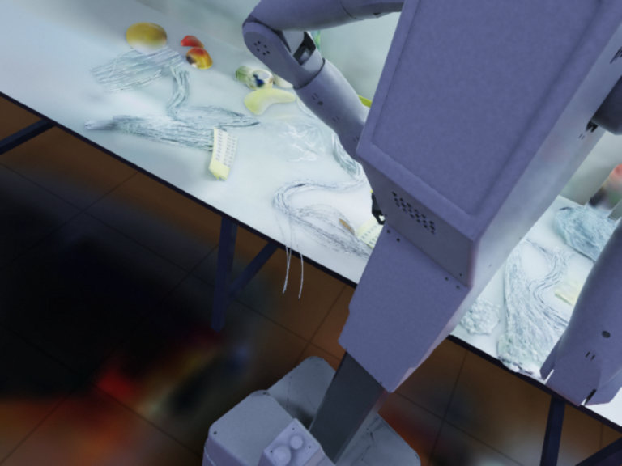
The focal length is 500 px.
Comparing the clear plastic bag at [297, 136] with point [327, 95], the object at greater depth is the clear plastic bag at [297, 136].
Of point [287, 154] and point [445, 143], the one in front from the camera's view is point [445, 143].
The z-distance from the camera to point [130, 57] is 1.89 m.
The segment joining point [377, 420] and the clear plastic bag at [297, 136] has a length of 0.97 m.
The direct distance between point [287, 154] and point [445, 143] works out to 1.17 m.
